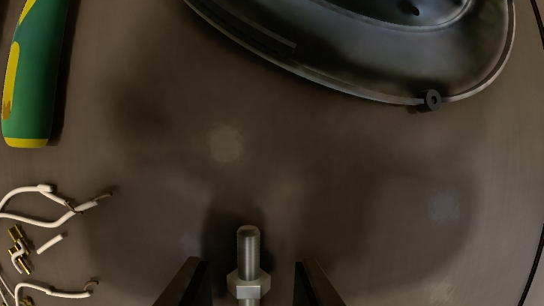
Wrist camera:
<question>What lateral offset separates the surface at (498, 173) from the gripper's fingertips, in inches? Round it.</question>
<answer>5 inches right</answer>
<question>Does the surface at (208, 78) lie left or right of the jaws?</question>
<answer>left</answer>
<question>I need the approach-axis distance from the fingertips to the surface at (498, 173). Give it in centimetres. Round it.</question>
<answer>1 centimetre</answer>
